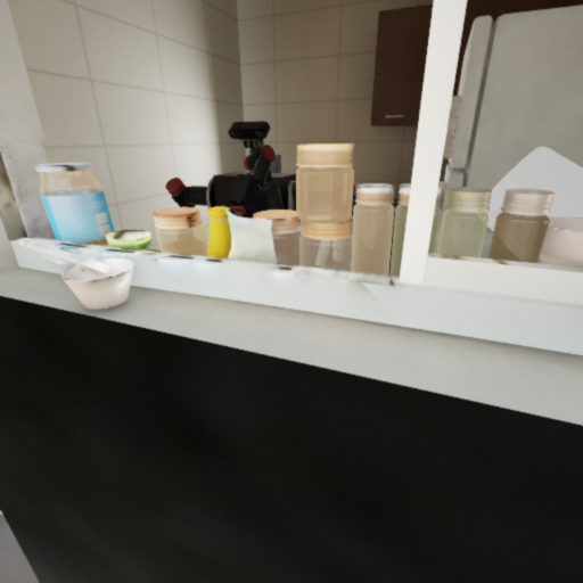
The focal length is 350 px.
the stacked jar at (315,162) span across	6.3 centimetres.
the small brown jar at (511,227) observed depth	31.9 centimetres.
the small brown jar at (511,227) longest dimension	6.5 centimetres.
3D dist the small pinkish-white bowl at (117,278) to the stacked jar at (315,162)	26.1 centimetres.
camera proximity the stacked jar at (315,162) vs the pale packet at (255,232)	The stacked jar.
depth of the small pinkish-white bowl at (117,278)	40.4 centimetres.
